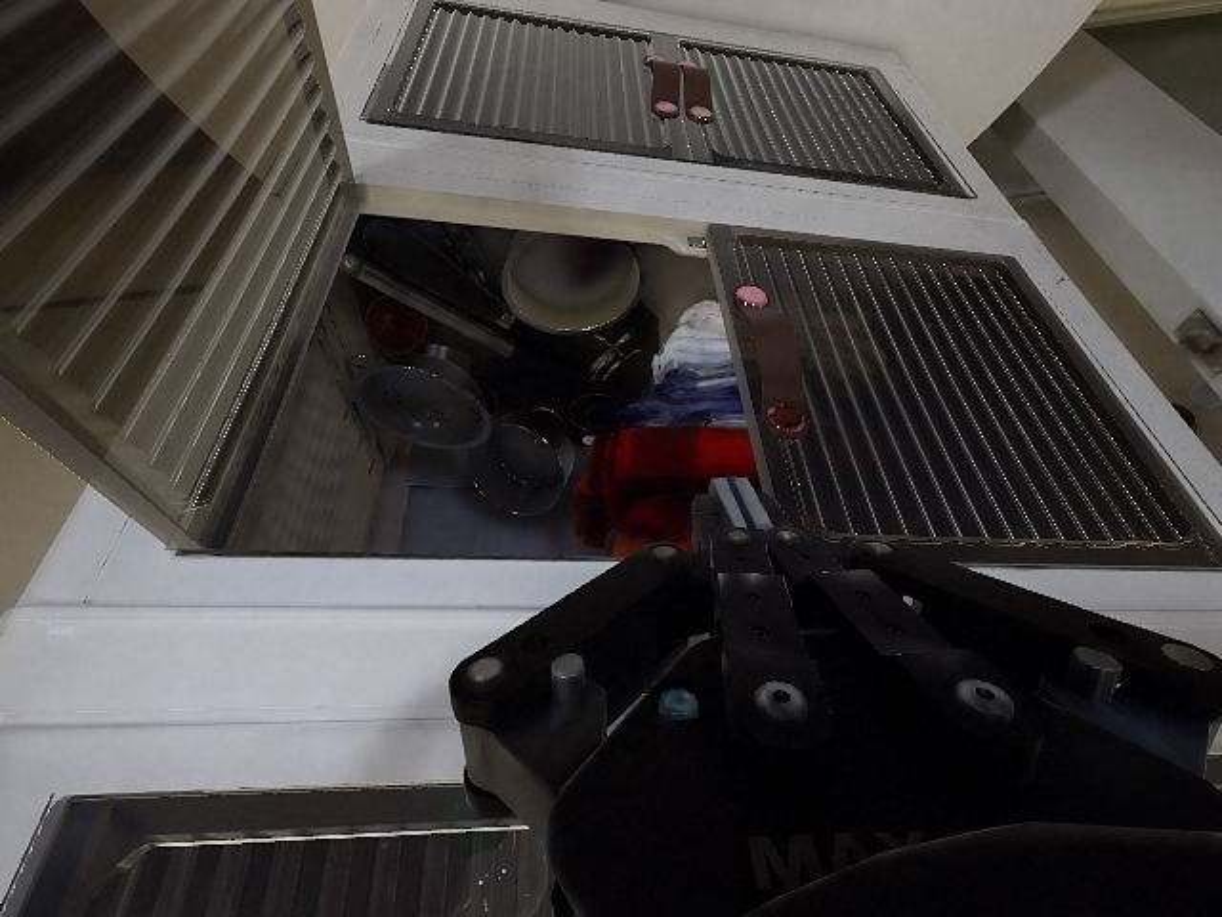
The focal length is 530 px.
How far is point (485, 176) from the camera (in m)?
0.289
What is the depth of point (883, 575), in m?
0.109
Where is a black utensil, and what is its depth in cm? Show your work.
Position in the image: (468, 291)
Edges: (366, 227), (584, 370)
Apparent size = √((584 − 366)² + (370 − 227)²) = 261 px
Real size ≈ 18.0 cm
Depth = focal length × real size ÷ apparent size = 530 × 18.0 ÷ 261 = 36.6 cm
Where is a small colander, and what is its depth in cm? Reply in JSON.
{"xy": [428, 392], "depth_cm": 42.1}
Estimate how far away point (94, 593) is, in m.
0.148
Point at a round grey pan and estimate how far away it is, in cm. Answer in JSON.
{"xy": [518, 484], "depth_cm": 48.0}
